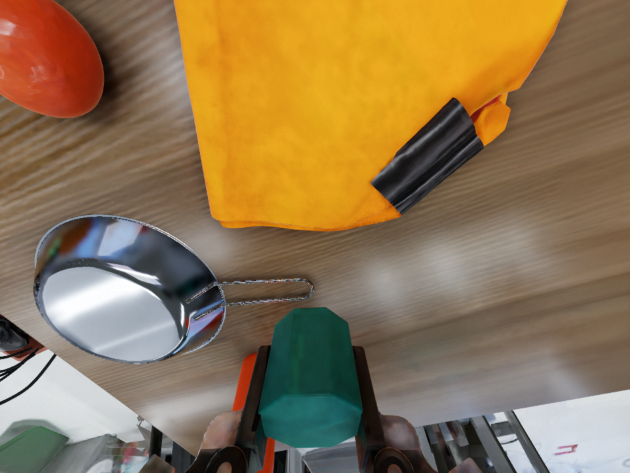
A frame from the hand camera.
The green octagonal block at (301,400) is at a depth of 3.0 inches.
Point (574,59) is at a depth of 4.2 inches.
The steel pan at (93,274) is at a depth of 5.3 inches.
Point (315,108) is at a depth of 3.9 inches.
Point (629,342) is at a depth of 7.6 inches.
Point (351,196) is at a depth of 4.4 inches.
